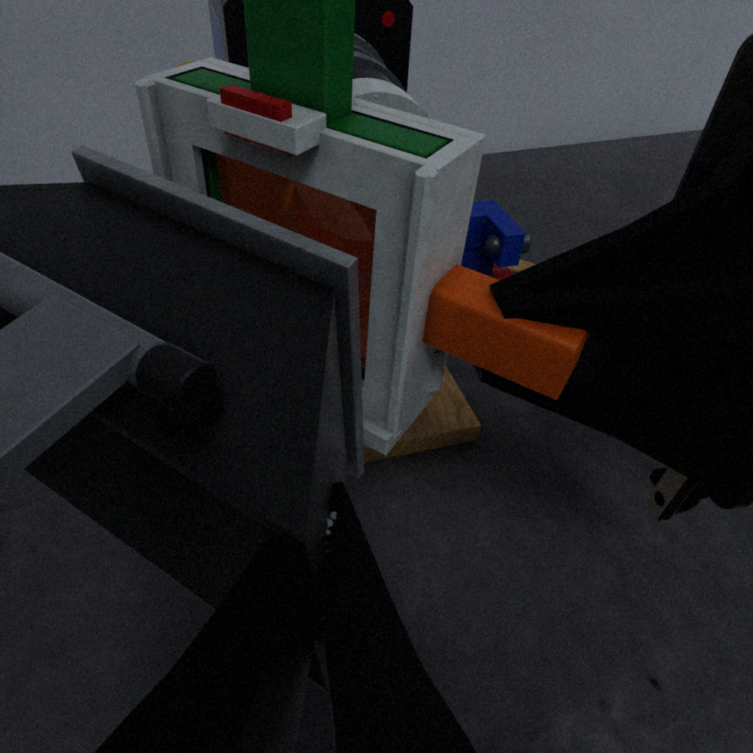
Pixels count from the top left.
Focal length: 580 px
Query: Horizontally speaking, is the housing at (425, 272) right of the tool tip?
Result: Yes
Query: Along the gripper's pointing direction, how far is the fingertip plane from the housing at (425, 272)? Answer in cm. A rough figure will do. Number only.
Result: 5
